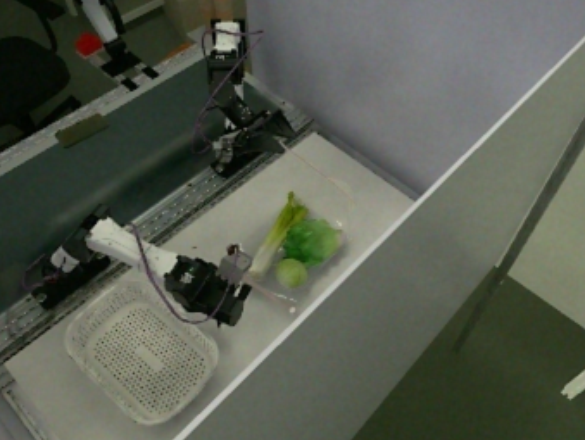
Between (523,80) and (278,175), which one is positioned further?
(278,175)

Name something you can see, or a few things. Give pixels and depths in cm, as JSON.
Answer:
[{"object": "green leafy vegetable", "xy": [311, 233], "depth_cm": 145.1}, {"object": "clear zip top bag", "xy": [330, 202], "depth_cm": 150.9}, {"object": "white plastic basket", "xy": [123, 311], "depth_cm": 143.5}]

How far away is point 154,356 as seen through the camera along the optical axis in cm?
136.6

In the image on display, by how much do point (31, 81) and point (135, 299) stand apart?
1.415 m

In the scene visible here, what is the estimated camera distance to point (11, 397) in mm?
1340

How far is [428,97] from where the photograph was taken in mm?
1373

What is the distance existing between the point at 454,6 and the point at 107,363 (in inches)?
46.31

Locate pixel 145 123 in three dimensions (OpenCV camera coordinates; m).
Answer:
(-0.492, -0.328, 1.824)

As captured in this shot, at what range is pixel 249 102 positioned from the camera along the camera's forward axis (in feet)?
6.164

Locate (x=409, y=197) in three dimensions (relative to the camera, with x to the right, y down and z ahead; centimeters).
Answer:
(37.2, -7.1, 166.2)

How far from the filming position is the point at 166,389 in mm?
1320

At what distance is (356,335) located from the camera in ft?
2.025

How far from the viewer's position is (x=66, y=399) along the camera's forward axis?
1.316 m

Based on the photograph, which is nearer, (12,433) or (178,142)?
(12,433)

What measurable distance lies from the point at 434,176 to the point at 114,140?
1.034 meters

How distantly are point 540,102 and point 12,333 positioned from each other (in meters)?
1.345

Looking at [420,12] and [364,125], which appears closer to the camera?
[420,12]

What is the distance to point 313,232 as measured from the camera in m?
1.454
